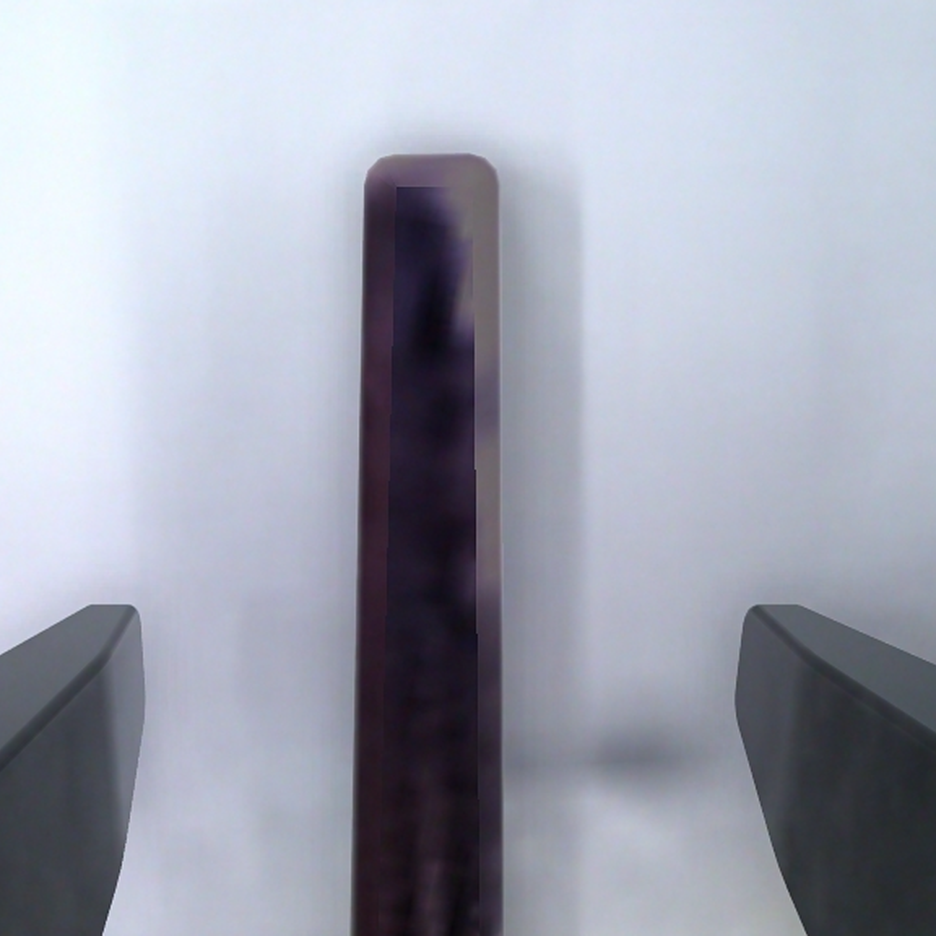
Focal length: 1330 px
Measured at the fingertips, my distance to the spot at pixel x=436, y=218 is 37 millimetres.
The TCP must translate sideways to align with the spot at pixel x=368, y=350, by 6 millimetres to the left.
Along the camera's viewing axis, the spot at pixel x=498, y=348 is 107 millimetres out.
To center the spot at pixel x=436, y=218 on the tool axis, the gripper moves 1 millimetre to the left and 36 millimetres up.
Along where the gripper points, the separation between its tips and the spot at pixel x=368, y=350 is 5 millimetres.
